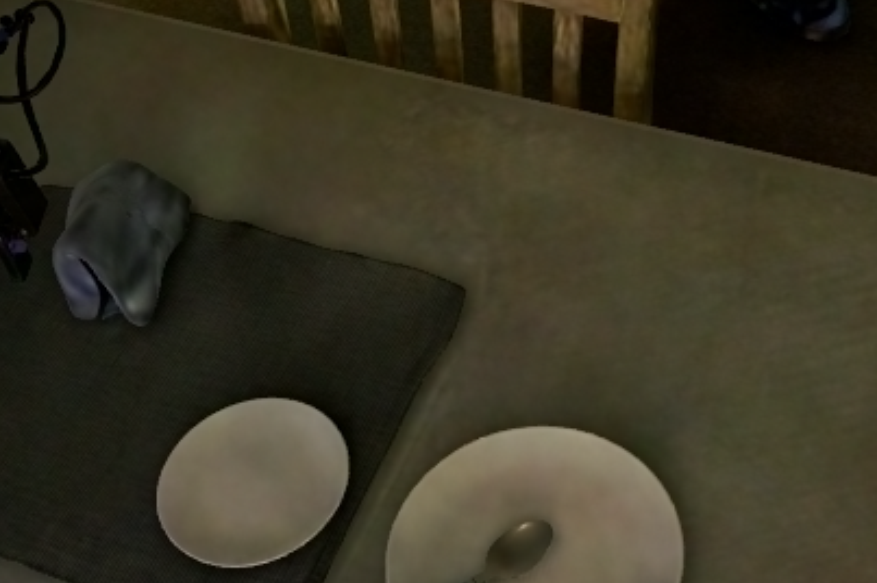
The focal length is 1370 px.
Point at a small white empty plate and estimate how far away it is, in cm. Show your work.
Location: (210, 490)
Endpoints: (163, 527), (343, 437)
Size in the image = √((343 − 163)² + (527 − 437)²) = 201 px
True size ≈ 14.1 cm
Depth = focal length × true size / size in the image = 1370 × 14.1 / 201 = 96.1 cm
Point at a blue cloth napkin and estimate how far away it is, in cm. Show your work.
Location: (103, 207)
Endpoints: (65, 223), (164, 262)
Size in the image = √((164 − 65)² + (262 − 223)²) = 106 px
True size ≈ 8.3 cm
Depth = focal length × true size / size in the image = 1370 × 8.3 / 106 = 107.3 cm
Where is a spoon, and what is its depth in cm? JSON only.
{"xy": [534, 540], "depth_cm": 91.1}
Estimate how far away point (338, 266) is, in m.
1.102
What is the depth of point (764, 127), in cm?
218.5
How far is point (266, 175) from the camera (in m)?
1.186
